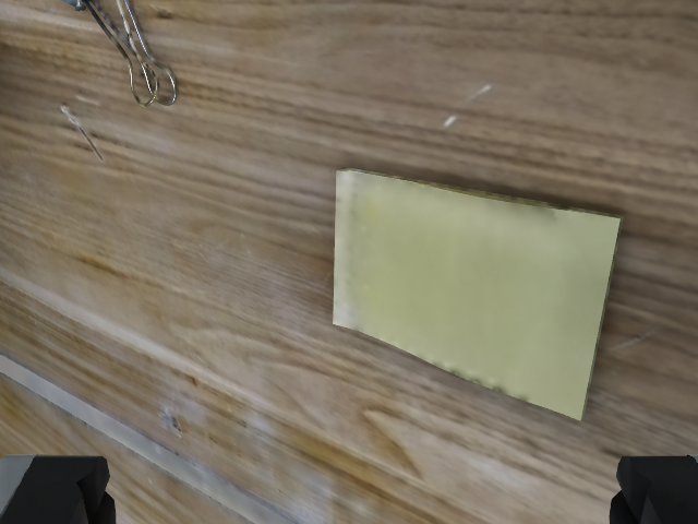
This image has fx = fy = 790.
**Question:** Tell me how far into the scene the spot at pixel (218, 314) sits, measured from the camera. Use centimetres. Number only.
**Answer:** 40.2

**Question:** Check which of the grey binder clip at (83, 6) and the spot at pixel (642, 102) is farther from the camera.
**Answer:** grey binder clip at (83, 6)

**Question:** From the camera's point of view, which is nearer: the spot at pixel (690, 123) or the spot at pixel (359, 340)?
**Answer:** spot at pixel (690, 123)

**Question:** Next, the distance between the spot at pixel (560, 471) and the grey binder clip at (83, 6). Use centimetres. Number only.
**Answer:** 29.7

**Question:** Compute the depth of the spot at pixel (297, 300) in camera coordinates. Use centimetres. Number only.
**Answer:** 36.2

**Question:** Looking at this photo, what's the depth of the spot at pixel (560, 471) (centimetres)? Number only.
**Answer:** 30.4

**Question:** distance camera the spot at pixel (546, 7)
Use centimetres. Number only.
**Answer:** 24.4

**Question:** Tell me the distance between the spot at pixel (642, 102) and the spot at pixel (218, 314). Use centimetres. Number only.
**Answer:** 23.8

